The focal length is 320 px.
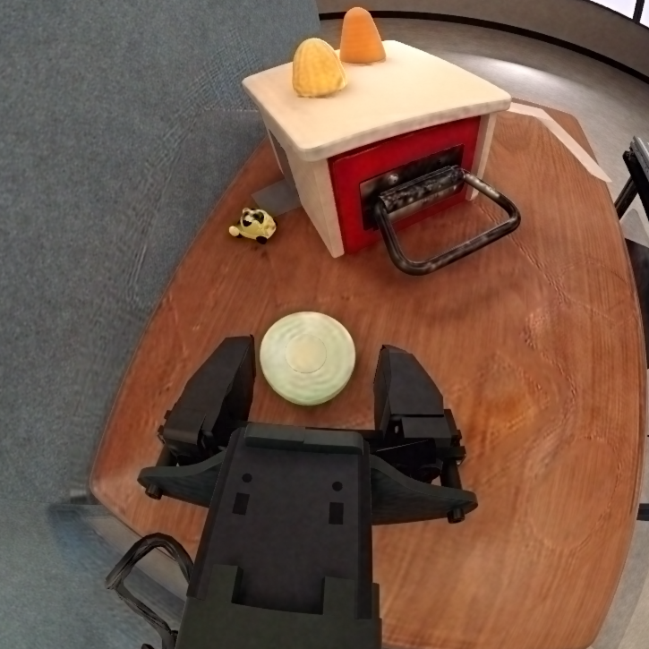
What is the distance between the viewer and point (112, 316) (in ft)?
0.692

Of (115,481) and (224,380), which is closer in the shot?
(224,380)

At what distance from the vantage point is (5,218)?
0.110 m

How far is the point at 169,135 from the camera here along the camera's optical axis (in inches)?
8.36

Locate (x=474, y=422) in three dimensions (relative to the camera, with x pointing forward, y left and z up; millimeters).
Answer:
(167, -87, -57)

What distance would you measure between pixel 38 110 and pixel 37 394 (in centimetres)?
18.0

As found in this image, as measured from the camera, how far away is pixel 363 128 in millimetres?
138

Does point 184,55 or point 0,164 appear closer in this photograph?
point 0,164

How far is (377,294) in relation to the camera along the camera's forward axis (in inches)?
8.38

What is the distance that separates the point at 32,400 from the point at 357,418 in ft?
0.713

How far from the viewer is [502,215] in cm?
22.5

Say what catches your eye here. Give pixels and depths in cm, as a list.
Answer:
- wooden drawer box (370, 92): 15.7 cm
- yellow ridged toy (316, 55): 13.9 cm
- green toy half cabbage (311, 359): 16.5 cm

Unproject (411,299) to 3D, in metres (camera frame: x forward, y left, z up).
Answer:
(0.207, -0.058, 0.017)

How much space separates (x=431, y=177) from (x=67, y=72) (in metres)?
0.251

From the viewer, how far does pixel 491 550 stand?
13.2 cm

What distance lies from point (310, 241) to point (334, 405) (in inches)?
4.99

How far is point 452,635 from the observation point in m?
0.112
